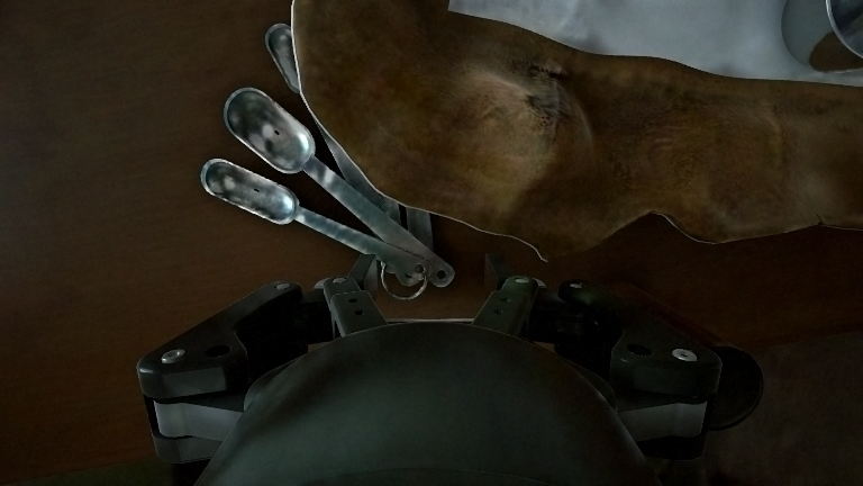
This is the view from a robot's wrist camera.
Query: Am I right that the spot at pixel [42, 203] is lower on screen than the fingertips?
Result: no
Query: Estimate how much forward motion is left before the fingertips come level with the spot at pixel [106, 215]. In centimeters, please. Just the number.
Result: 1.0
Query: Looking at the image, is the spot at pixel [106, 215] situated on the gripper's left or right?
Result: left
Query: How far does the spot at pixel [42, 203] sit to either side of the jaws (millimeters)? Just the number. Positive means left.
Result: +191
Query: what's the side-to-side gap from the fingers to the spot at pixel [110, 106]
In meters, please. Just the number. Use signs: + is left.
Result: +0.150
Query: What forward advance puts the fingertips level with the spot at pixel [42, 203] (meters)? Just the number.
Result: 0.010
